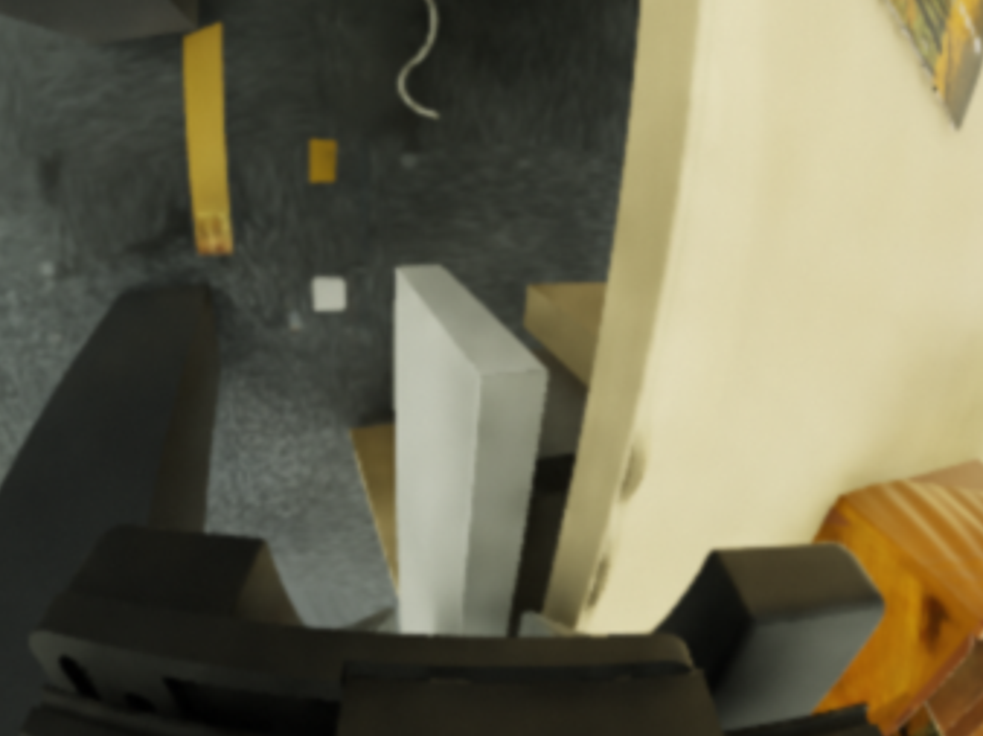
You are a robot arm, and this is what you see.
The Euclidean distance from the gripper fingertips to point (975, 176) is 20.1 cm.
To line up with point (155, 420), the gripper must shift left.
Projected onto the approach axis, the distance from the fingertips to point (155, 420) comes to 25.6 cm.
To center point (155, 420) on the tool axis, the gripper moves 25.3 cm to the left and 7.8 cm down.
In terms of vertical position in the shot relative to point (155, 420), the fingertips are further down.
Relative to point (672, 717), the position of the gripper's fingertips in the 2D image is higher.
